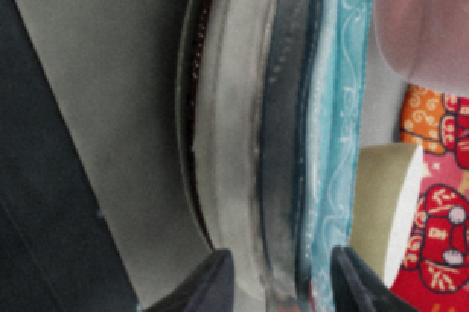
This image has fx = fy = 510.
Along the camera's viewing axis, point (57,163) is 15 cm out.
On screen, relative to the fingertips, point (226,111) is higher.
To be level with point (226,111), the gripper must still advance 3 cm.
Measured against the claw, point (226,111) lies left.
